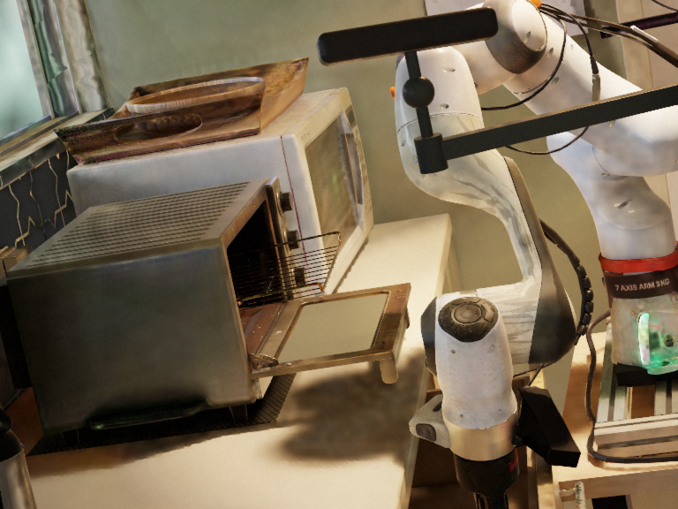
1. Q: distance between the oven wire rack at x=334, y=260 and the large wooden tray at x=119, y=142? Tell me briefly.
approx 52 centimetres
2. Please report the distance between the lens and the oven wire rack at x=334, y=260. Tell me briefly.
Roughly 210 centimetres from the viewpoint.
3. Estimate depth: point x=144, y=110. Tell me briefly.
Depth: 255 centimetres.
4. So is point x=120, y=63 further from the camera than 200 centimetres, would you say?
Yes
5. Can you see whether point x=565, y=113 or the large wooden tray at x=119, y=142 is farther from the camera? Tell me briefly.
It's the large wooden tray at x=119, y=142.
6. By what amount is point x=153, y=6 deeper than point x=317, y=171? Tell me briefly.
51 centimetres farther.
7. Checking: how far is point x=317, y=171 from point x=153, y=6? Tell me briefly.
Roughly 71 centimetres.
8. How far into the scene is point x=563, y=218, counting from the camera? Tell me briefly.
It's 298 centimetres away.
